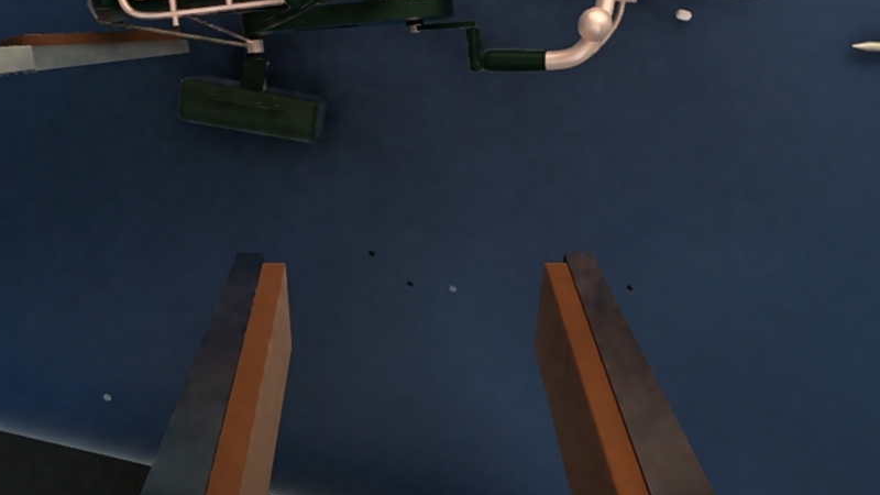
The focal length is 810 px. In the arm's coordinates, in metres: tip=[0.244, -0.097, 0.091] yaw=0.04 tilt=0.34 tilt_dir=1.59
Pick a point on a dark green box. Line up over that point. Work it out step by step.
Dark green box: pixel (277, 108)
Where the gripper would land: (394, 170)
Gap right in the image ≈ -0.034 m
Gap up in the image ≈ 0.022 m
Image right, in the arm's axes = (cos(yaw), sin(yaw)) = (cos(0.04), sin(0.04)) = (0.999, 0.040)
Image up, in the arm's axes = (-sin(yaw), cos(yaw)) = (-0.040, 0.999)
Move = gap right * image right + gap up * image up = -0.034 * (0.999, 0.040) + 0.022 * (-0.040, 0.999) = (-0.035, 0.021) m
Goal = tip + move = (0.244, -0.097) + (-0.035, 0.021) = (0.209, -0.076) m
Length of the move = sqrt((-0.035)^2 + 0.021^2) = 0.041 m
Lined up to begin with (within 0.02 m)? 0.041 >= 0.02, so no
